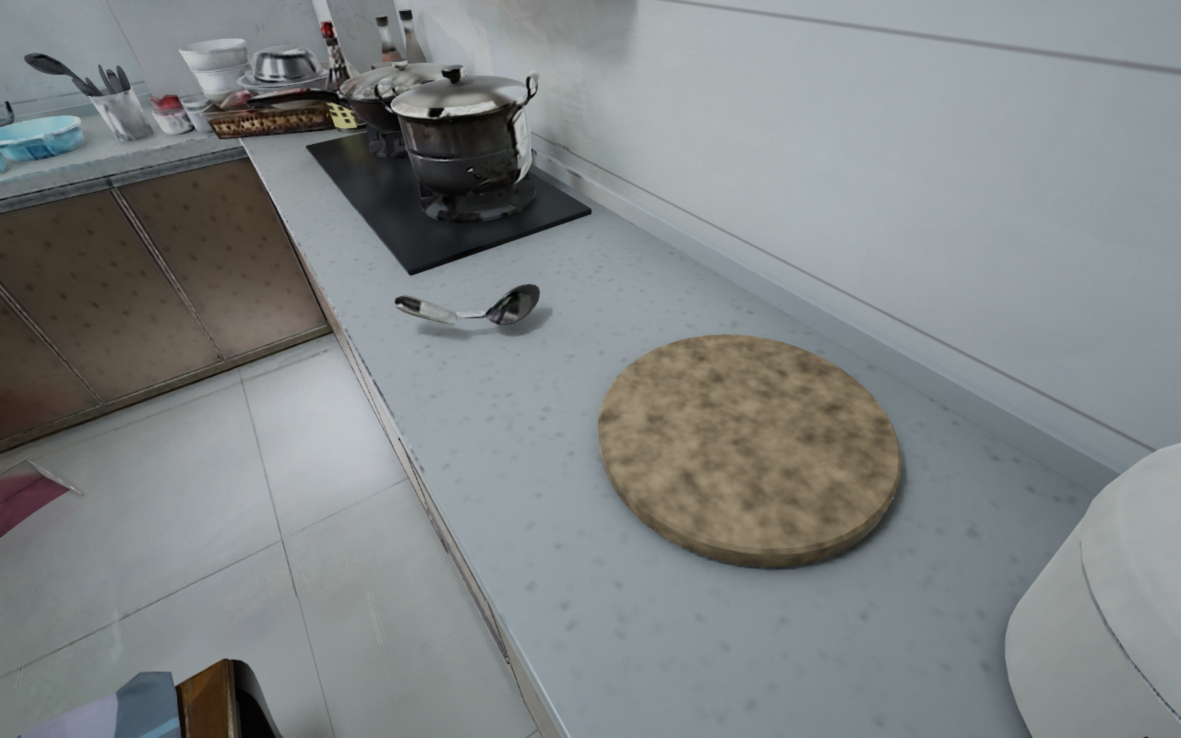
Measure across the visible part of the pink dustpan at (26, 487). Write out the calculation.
True size ≈ 16.2 cm
Edge pixels: (15, 465), (38, 510)
Size in pixels = sqrt((38 - 15)^2 + (510 - 465)^2) = 51 px
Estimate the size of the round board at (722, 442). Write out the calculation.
True size ≈ 31.9 cm
Edge pixels: (602, 402), (893, 499)
Size in pixels = sqrt((893 - 602)^2 + (499 - 402)^2) = 307 px
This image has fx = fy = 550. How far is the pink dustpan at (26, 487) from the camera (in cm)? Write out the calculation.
Depth = focal length * true size / size in pixels = 550 * 16.2 / 51 = 174.7 cm
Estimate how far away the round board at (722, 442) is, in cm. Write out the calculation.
Depth = focal length * true size / size in pixels = 550 * 31.9 / 307 = 57.1 cm
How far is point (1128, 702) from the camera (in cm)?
31.4
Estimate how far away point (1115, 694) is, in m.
0.321
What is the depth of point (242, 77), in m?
1.584
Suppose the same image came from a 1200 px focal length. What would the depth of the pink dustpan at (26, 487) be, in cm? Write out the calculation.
Depth = focal length * true size / size in pixels = 1200 * 16.2 / 51 = 381.2 cm
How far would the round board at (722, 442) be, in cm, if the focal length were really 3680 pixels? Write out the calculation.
Depth = focal length * true size / size in pixels = 3680 * 31.9 / 307 = 382.4 cm
